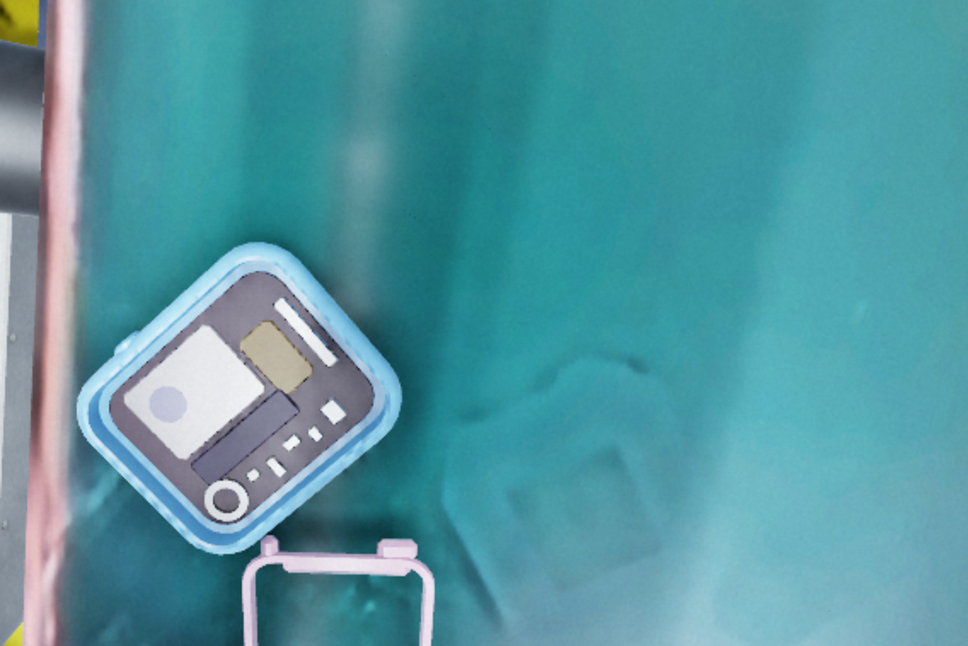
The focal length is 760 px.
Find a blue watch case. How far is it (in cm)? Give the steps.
Location: (186, 413)
Opposite edges: (134, 489), (344, 312)
Size in the image = sqrt((344 - 134)^2 + (489 - 312)^2) = 275 px
Real size: about 4.6 cm
Distance = focal length * real size / size in the image = 760 * 4.6 / 275 = 12.7 cm
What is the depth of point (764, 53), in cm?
12.2
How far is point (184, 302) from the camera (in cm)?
12.1
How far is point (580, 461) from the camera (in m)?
0.139
